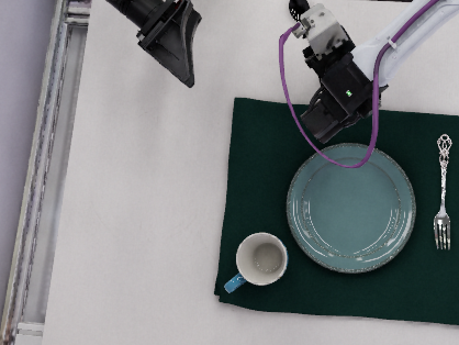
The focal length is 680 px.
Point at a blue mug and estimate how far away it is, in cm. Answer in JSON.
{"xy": [255, 265], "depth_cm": 118.5}
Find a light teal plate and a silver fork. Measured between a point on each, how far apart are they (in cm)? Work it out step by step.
Light teal plate: at (333, 236), depth ≈ 118.6 cm
Silver fork: at (441, 215), depth ≈ 118.3 cm
Offset across the image ≈ 19.1 cm
Depth offset = 118.6 − 118.3 = 0.3 cm
Total distance = √(offset across the image² + depth offset²) = √(19.1² + 0.3²) = 19.1 cm
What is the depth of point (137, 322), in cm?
119.5
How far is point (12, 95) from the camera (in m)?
1.255
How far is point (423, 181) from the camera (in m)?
1.201
